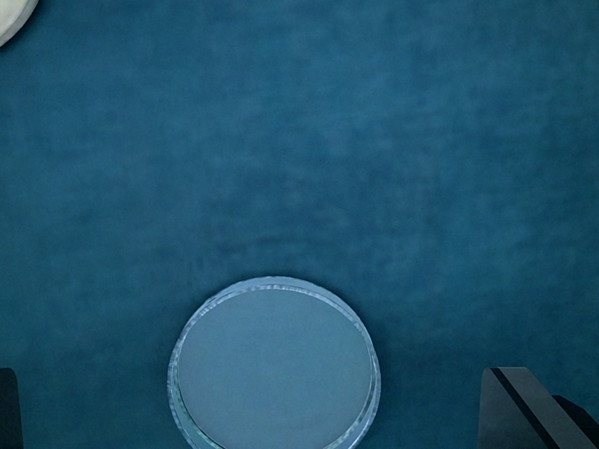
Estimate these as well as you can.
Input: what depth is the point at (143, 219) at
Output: 6.8 inches
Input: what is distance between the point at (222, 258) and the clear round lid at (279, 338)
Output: 1.1 inches
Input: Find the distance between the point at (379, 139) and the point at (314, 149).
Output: 0.7 inches
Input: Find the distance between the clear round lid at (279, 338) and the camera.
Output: 7.0 inches
